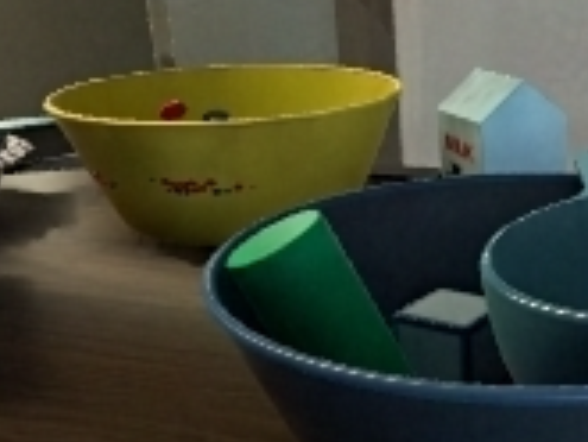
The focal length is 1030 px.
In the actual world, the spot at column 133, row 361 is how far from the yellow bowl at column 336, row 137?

0.156 meters

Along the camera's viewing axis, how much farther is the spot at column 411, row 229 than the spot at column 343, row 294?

0.071 meters

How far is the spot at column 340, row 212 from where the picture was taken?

0.339 meters

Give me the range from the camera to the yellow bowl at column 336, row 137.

0.493 meters

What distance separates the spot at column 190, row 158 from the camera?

0.482 meters

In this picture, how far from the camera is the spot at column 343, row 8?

2.036 meters

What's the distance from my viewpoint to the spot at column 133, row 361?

0.394 meters

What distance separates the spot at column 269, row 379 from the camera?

0.239 meters

